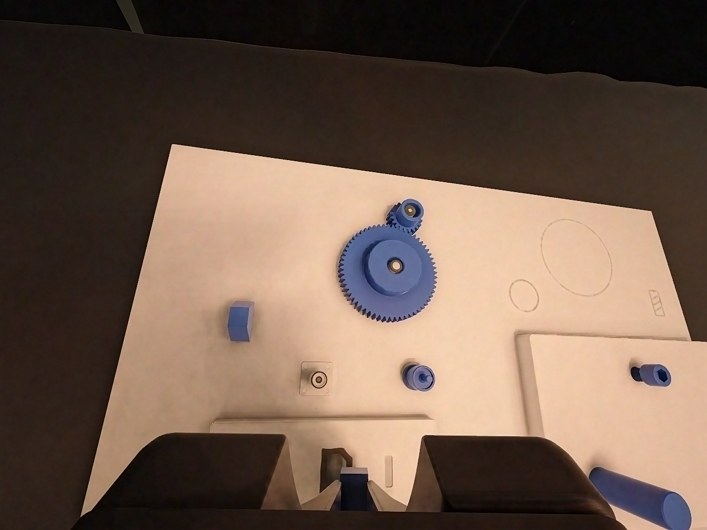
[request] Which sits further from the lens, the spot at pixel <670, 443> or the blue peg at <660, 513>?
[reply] spot at pixel <670, 443>
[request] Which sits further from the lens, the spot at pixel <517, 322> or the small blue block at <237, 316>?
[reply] spot at pixel <517, 322>
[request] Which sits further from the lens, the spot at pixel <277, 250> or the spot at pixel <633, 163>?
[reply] spot at pixel <633, 163>
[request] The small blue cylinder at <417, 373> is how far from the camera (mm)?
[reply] 171
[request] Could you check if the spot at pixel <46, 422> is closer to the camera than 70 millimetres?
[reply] no
